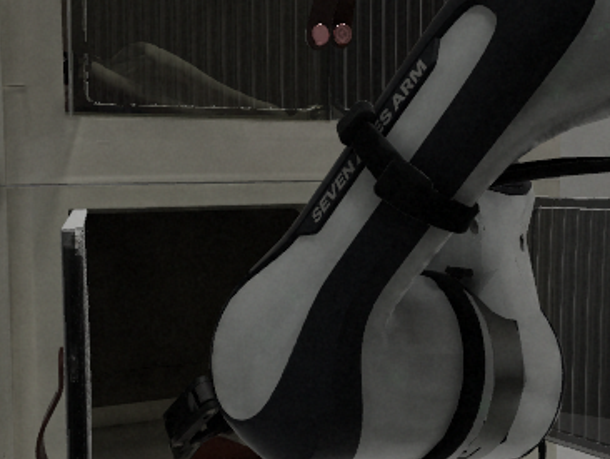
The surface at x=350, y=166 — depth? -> ~335 mm.
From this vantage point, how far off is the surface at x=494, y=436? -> ~389 mm.
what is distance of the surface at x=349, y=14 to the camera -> ~598 mm.
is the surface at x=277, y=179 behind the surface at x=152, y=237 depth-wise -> No.
